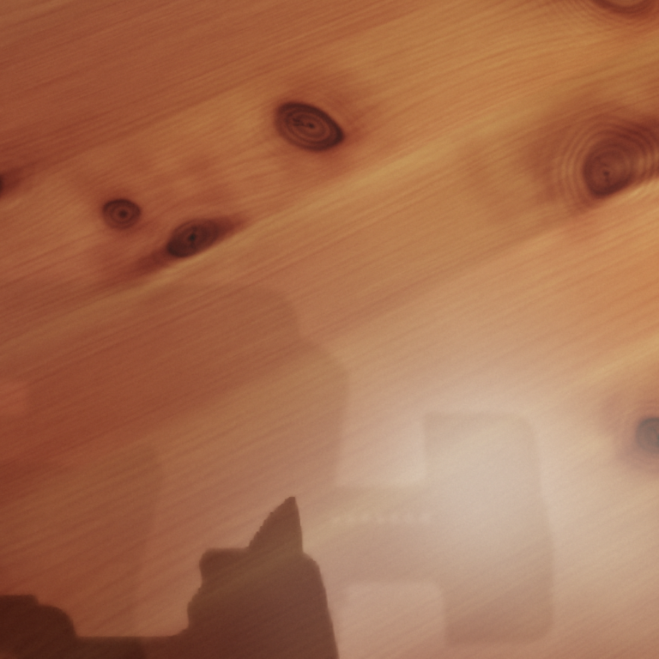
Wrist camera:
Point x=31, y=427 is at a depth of 23cm.
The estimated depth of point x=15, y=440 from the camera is 22cm.
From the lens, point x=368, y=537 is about 23cm away.
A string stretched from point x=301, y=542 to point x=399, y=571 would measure 3cm.
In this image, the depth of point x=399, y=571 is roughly 23cm.
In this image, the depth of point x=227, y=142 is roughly 25cm.
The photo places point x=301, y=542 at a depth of 22cm.
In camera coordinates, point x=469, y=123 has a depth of 26cm.
